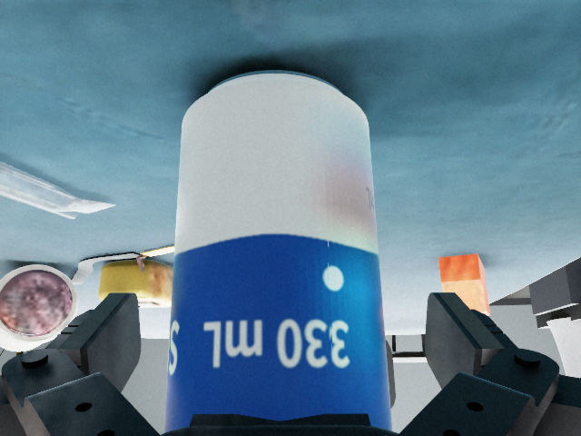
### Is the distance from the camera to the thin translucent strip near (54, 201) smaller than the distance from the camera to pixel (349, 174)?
No.

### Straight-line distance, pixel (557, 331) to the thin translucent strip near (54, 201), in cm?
About 73.4 cm, straight-line.

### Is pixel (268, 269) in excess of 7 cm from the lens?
Yes.

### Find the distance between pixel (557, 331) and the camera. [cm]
It's roughly 73.5 cm from the lens.

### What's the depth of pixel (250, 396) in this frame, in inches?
About 4.5 in.

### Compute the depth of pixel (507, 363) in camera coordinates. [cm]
The depth is 10.1 cm.

